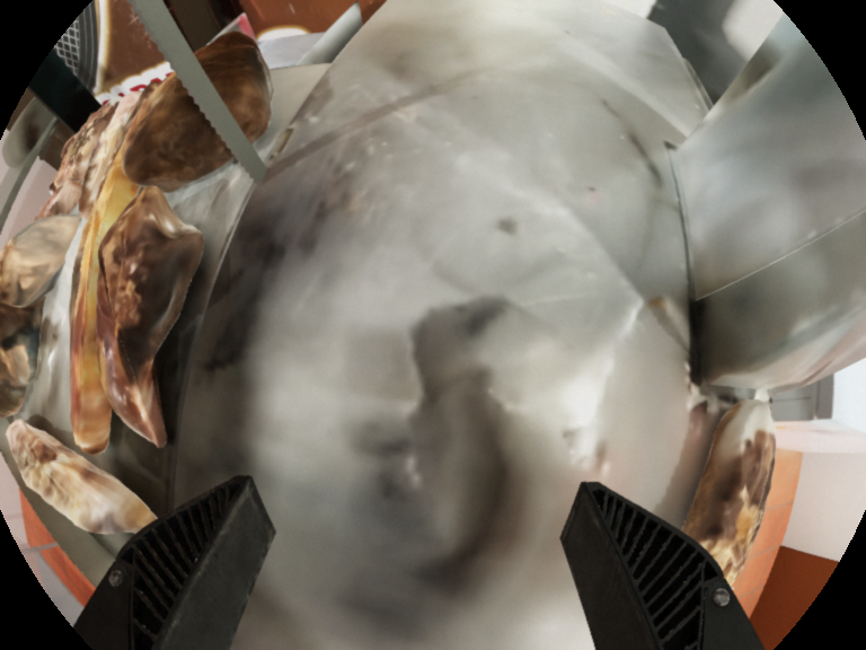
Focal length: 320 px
With the gripper as reference, the saw blade near (x=185, y=71) sits to the left.
To line the gripper up with the point at (x=695, y=269), it needs to move 7.0 inches right.
Aiming the tool tip at the point at (x=80, y=293) without moving forward requires 10.3 inches left and 2.1 inches up.
In the pointing direction, the distance still to close between the jaws and the saw blade near (x=185, y=71) is 1.9 inches.
Seen from the wrist camera, the point at (x=731, y=126) is offset from the fingertips by 7.8 inches right.
The point at (x=80, y=293) lies ahead of the gripper tips, along the gripper axis, by 2.5 inches.
The forward offset of the point at (x=695, y=269) from the gripper's fingertips along the tool axis is 3.9 inches.
The point at (x=731, y=126) lies ahead of the gripper tips, along the gripper axis, by 3.3 inches.
